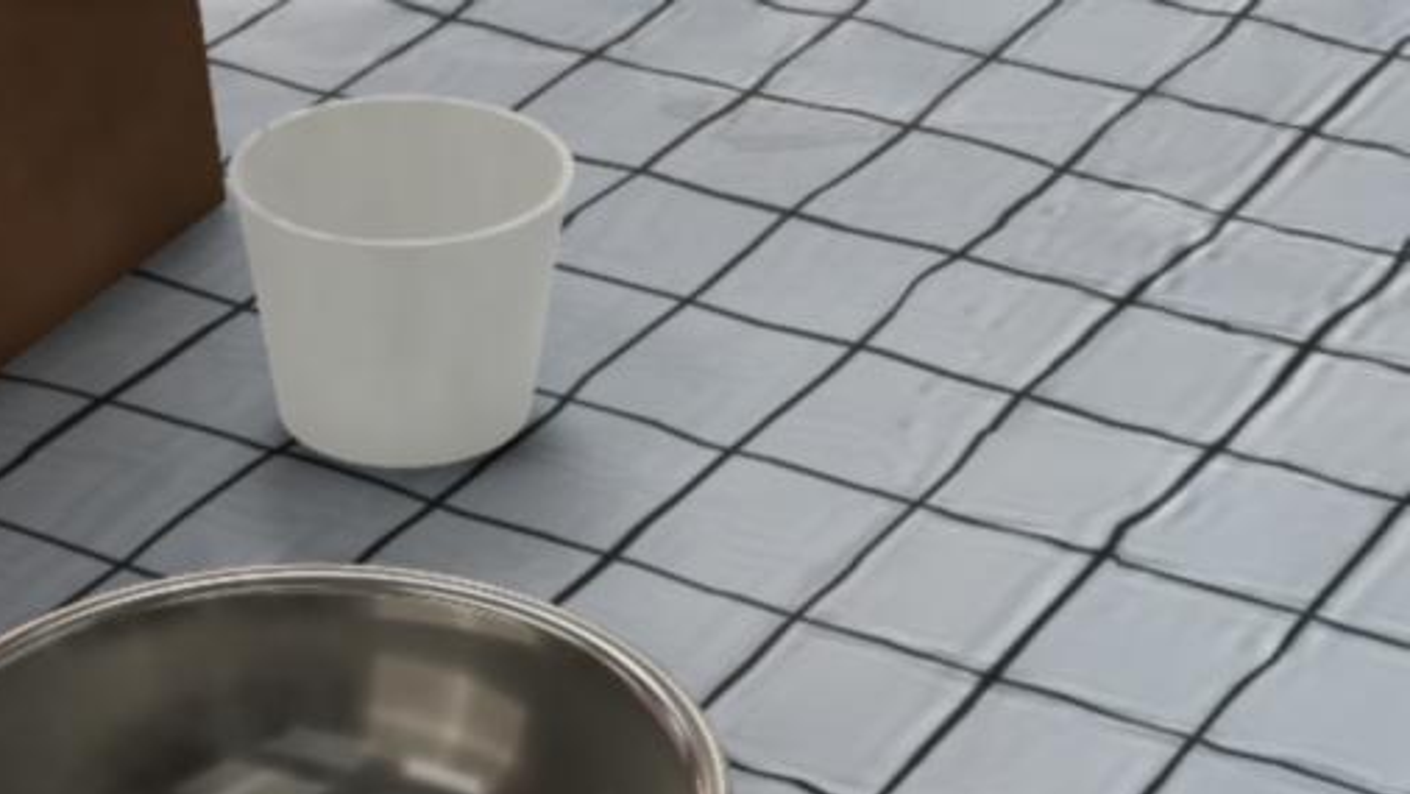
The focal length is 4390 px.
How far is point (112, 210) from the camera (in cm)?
87.8
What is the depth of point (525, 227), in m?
0.80
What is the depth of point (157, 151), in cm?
88.9
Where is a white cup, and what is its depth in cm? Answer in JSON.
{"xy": [391, 318], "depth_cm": 79.6}
